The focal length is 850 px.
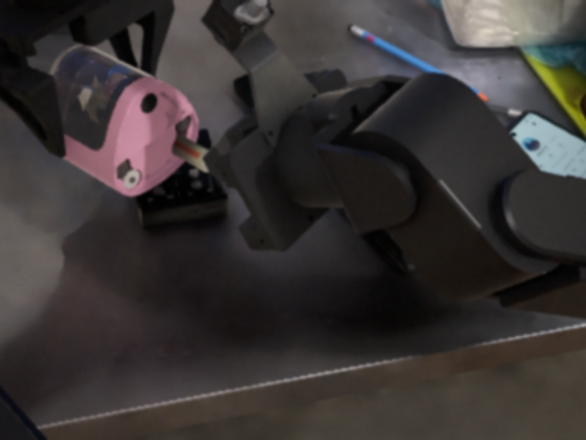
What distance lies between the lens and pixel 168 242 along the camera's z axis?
649 millimetres

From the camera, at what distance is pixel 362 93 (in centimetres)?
44.4

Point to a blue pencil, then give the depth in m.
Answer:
[371, 38], 0.811 m

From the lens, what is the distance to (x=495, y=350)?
0.62 meters

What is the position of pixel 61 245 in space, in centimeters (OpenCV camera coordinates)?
(-17.3, 1.9, 63.9)

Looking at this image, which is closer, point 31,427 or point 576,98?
point 31,427

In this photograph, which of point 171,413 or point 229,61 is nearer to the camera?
point 171,413

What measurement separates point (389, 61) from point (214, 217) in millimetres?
255

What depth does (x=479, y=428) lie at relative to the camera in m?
1.35

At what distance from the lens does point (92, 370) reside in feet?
1.89

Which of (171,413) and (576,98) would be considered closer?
(171,413)

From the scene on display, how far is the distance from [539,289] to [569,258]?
0.04 m

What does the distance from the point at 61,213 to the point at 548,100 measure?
45.1 centimetres

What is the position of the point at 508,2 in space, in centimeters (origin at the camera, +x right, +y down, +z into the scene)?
(19.8, -19.9, 76.9)

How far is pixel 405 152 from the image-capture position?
39.0 centimetres

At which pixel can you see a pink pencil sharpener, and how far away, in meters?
[154,106], 0.536 meters

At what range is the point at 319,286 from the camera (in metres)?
0.63

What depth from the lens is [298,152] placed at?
0.45 m

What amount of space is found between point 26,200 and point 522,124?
1.380ft
